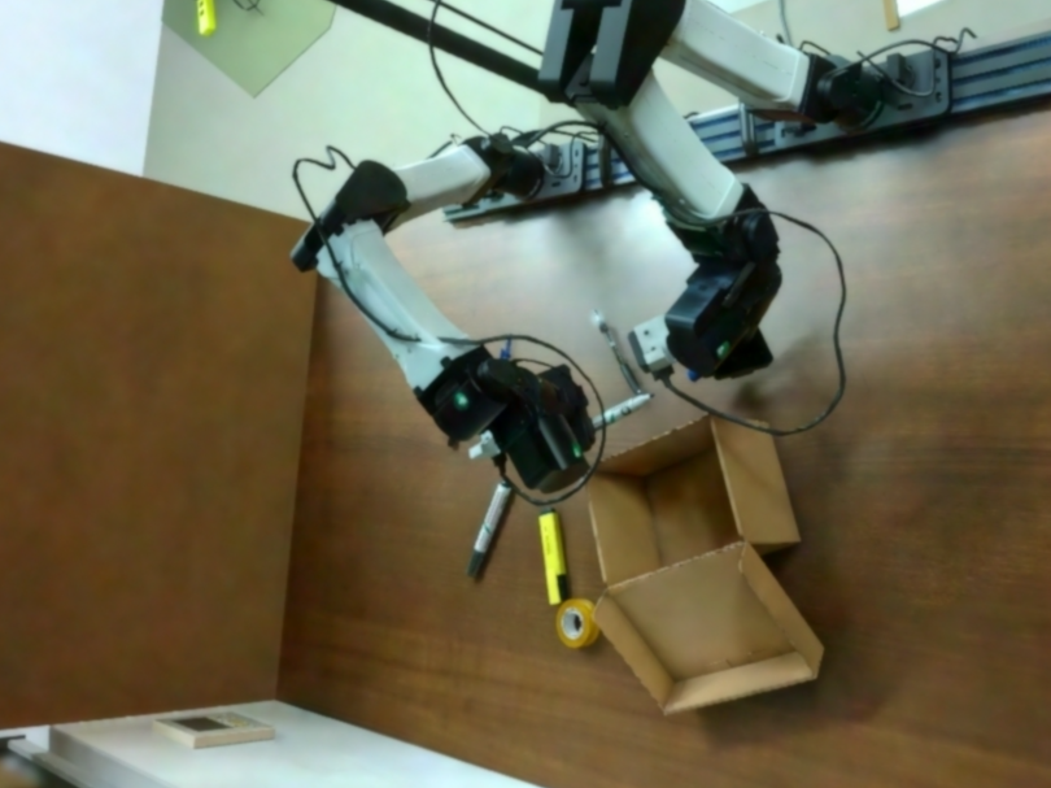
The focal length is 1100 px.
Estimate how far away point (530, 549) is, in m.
1.418
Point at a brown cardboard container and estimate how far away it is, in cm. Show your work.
Pixel: (662, 583)
Edge pixels: (660, 434), (727, 700)
Size in pixels = √((727 - 660)² + (700 - 434)²) = 274 px
Real size ≈ 27.7 cm
Depth = focal length · real size / size in pixels = 1100 · 27.7 / 274 = 111.2 cm
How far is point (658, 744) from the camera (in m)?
1.221
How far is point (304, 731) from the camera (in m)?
1.557
